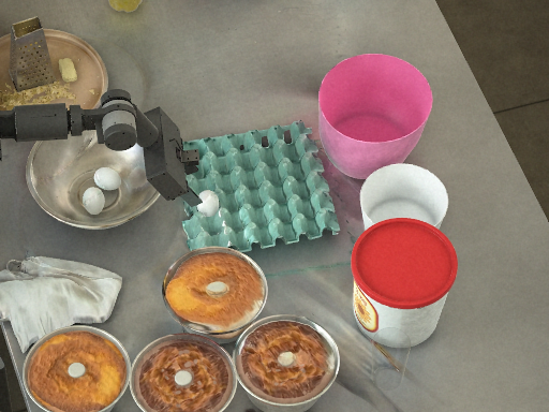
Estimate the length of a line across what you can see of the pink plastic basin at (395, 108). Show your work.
Actual size: about 22.9 cm
Opposite edges: (318, 116), (428, 116)
Apparent size = 428 - 318 = 110 px
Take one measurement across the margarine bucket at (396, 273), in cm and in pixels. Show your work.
Actual size: about 18.3 cm
Opposite edges: (351, 270), (450, 289)
Apparent size = sqrt((450 - 351)^2 + (289 - 270)^2) = 101 px
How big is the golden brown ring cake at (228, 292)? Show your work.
Actual size: about 18.3 cm
Opposite edges: (166, 292), (263, 292)
Apparent size = 263 - 166 = 97 px
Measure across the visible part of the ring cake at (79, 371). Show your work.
Actual size: about 18.0 cm
Opposite edges: (27, 371), (126, 371)
Apparent size = 126 - 27 = 99 px
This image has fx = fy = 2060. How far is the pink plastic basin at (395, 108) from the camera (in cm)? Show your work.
Depth = focal length * actual size / apparent size = 2060 * 22.9 / 110 = 428.9 cm
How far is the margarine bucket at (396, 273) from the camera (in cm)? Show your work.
Depth = focal length * actual size / apparent size = 2060 * 18.3 / 101 = 373.2 cm
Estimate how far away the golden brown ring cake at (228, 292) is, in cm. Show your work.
Depth = focal length * actual size / apparent size = 2060 * 18.3 / 97 = 388.6 cm
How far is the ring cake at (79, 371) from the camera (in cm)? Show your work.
Depth = focal length * actual size / apparent size = 2060 * 18.0 / 99 = 374.5 cm
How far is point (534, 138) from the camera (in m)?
5.261
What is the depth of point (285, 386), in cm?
375.2
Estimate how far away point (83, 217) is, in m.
4.059
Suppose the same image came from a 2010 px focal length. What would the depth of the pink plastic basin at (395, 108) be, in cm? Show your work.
Depth = focal length * actual size / apparent size = 2010 * 22.9 / 110 = 418.4 cm
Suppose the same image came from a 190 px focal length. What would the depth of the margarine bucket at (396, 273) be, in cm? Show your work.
Depth = focal length * actual size / apparent size = 190 * 18.3 / 101 = 34.4 cm
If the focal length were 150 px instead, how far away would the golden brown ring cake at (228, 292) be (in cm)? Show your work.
Depth = focal length * actual size / apparent size = 150 * 18.3 / 97 = 28.3 cm
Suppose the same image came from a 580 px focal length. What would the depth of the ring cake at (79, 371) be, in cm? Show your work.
Depth = focal length * actual size / apparent size = 580 * 18.0 / 99 = 105.5 cm
